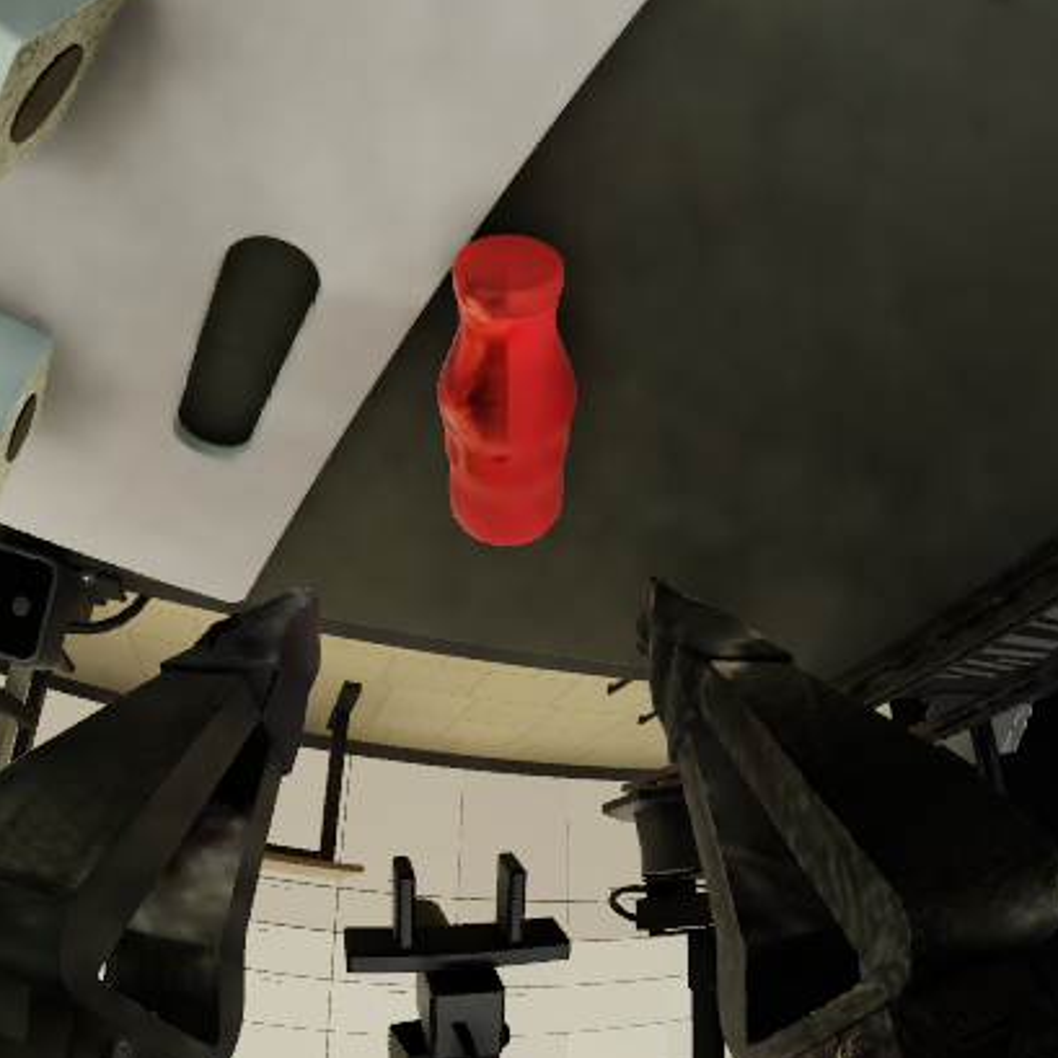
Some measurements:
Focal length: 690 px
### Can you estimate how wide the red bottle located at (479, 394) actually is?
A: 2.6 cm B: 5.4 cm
A: 2.6 cm

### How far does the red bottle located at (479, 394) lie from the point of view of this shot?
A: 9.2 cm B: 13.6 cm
B: 13.6 cm

